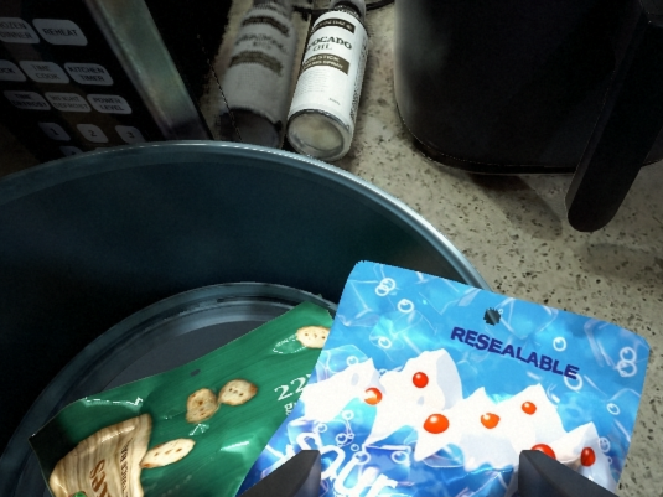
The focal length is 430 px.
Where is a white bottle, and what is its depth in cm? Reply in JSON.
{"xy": [327, 66], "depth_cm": 33.9}
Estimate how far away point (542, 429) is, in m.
0.105
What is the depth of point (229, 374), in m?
0.214
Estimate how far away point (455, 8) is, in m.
0.254
